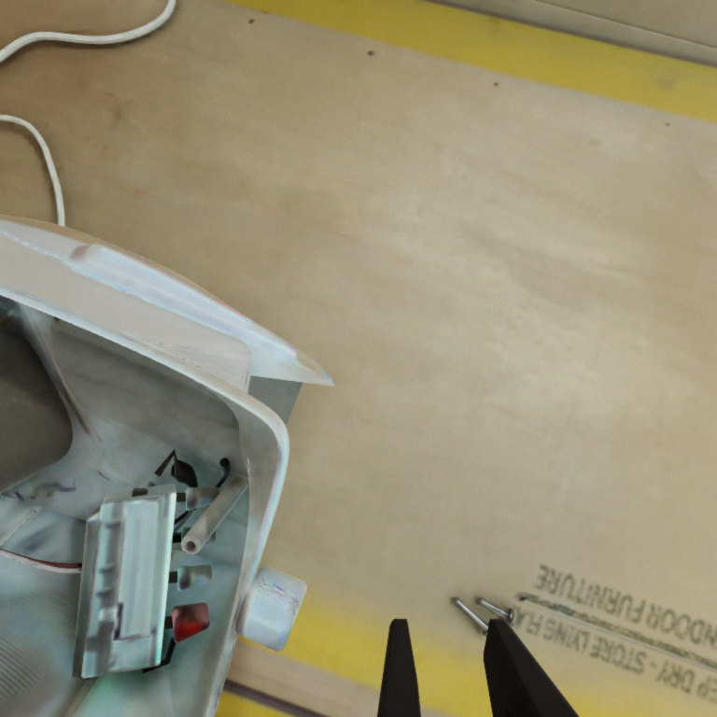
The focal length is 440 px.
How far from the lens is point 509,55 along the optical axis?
0.997 ft

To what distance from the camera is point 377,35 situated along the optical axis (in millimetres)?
308

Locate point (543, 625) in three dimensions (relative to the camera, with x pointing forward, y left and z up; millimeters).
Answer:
(230, -97, -140)

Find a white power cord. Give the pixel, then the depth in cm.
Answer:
(51, 170), 27.1 cm

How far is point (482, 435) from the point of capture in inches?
9.87

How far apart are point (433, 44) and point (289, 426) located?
27.9 centimetres

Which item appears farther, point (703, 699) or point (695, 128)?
point (695, 128)

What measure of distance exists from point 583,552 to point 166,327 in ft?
0.779

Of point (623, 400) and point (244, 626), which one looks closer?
point (244, 626)

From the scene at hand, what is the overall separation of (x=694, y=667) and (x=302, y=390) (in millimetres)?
251

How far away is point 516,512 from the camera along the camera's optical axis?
242 mm

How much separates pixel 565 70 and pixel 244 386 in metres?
0.312

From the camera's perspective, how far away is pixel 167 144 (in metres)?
0.291

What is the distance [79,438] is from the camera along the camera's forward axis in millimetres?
217

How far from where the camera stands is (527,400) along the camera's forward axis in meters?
0.255

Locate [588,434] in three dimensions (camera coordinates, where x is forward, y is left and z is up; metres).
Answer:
(0.251, -0.131, -0.043)

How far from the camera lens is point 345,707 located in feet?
0.732

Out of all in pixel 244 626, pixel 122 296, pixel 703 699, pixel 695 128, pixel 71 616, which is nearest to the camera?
pixel 244 626
